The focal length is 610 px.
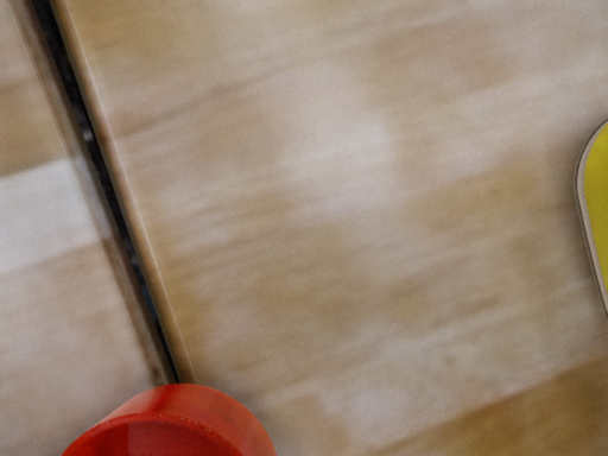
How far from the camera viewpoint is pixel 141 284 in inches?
44.71

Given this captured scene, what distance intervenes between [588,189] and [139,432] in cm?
16.4

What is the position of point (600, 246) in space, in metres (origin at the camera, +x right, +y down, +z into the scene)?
(0.098, 0.006, 0.203)

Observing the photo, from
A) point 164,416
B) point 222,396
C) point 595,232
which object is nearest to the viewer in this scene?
point 164,416

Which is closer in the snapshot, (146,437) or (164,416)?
(164,416)

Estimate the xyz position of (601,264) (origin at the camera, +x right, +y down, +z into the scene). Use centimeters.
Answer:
(10.0, 1.2, 20.5)

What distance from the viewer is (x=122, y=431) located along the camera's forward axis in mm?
188

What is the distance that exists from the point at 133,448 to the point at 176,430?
15 millimetres

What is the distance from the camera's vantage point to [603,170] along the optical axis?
19.2cm

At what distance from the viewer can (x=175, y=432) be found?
0.19 meters

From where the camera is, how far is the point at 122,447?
0.617 ft

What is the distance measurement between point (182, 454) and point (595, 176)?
0.516 feet

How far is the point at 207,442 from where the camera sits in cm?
18.6

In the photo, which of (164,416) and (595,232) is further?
(595,232)

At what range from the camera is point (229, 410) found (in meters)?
0.17

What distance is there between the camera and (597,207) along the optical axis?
0.649 feet

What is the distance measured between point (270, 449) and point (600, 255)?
0.12 m

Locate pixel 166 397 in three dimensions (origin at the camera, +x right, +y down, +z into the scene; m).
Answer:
(-0.038, 0.047, 0.171)

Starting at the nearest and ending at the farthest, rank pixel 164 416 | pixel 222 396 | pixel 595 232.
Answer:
pixel 164 416
pixel 222 396
pixel 595 232

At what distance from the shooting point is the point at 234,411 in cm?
17.6

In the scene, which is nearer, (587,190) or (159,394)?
(159,394)

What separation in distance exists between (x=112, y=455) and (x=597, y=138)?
7.33 inches
